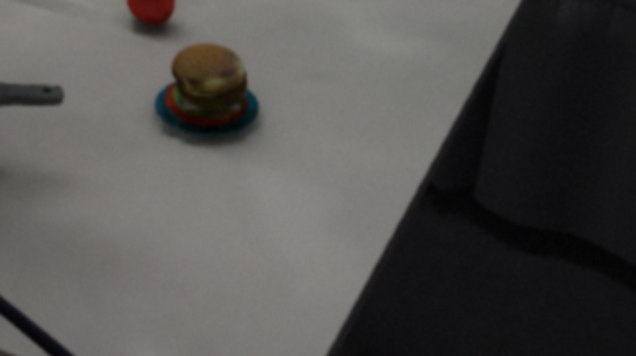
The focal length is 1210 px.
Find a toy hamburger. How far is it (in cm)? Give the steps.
Position in the image: (216, 77)
Edge pixels: (172, 67), (244, 67)
Size in pixels = 244 - 172 = 72 px
Actual size ≈ 6.6 cm
Distance from the camera = focal length · actual size / size in pixels = 1210 · 6.6 / 72 = 110.9 cm
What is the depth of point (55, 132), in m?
1.117
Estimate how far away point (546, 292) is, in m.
2.153
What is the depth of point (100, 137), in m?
1.116
